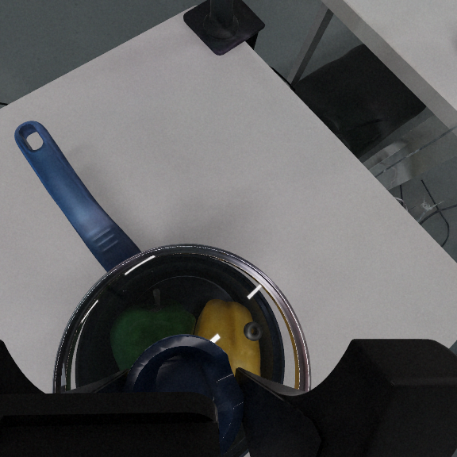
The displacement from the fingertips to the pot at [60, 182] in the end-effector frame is 108 mm left, 91 mm up and 121 mm forward.
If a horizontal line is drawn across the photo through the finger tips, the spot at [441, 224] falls above it.
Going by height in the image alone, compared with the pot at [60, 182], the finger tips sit lower.
